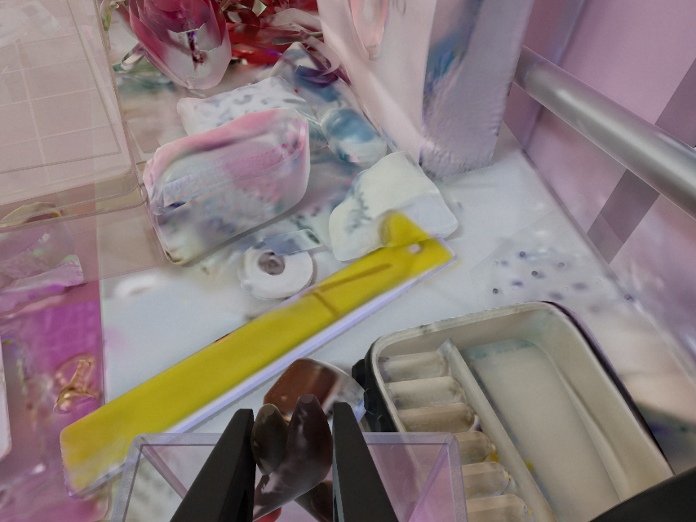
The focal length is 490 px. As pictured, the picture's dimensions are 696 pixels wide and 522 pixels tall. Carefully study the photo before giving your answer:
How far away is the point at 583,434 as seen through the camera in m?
0.225

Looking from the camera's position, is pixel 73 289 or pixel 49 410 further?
pixel 73 289

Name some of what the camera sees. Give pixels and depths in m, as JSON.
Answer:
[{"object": "yellow plastic strip", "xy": [150, 403], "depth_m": 0.217}, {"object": "red artificial rose", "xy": [192, 48], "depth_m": 0.337}, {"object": "pink pouch", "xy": [273, 175], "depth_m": 0.271}]

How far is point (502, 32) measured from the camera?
0.264 meters

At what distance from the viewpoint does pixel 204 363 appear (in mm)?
231

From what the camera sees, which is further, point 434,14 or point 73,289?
point 73,289

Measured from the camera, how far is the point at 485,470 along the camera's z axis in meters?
0.190

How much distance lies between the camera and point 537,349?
25.1cm

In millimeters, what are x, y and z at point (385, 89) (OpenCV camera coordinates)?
(24, -111, 321)

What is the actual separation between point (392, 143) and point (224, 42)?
0.489 ft

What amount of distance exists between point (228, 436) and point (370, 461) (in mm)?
28

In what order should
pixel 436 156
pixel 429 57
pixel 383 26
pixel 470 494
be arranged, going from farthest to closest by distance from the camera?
pixel 436 156, pixel 383 26, pixel 429 57, pixel 470 494

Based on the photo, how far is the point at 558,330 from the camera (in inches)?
9.43

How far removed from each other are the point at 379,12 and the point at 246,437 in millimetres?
271

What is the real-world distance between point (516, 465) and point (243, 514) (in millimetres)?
137

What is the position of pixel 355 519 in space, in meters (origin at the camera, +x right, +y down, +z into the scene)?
(0.001, 0.036, 0.070)

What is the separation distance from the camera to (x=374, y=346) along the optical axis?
8.26 inches

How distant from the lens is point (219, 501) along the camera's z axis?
0.247 ft
